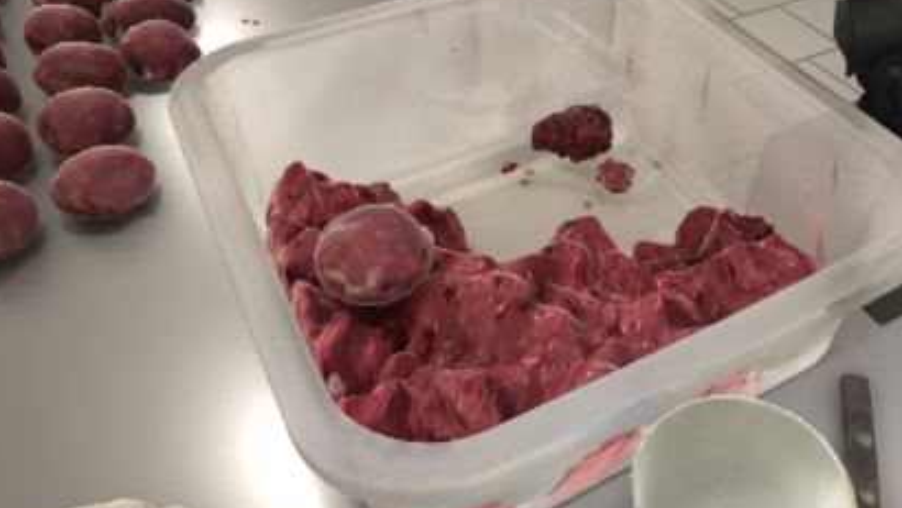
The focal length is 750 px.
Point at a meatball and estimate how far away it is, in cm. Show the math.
Position in the image: (150, 49)
Endpoints: (132, 72), (180, 28)
Apparent size = sqrt((180 - 132)^2 + (72 - 28)^2) = 65 px
Real size ≈ 6.2 cm
Distance = focal length * real size / apparent size = 750 * 6.2 / 65 = 71.5 cm
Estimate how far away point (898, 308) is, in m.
0.782
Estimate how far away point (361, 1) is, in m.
0.855
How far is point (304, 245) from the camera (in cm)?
48.5
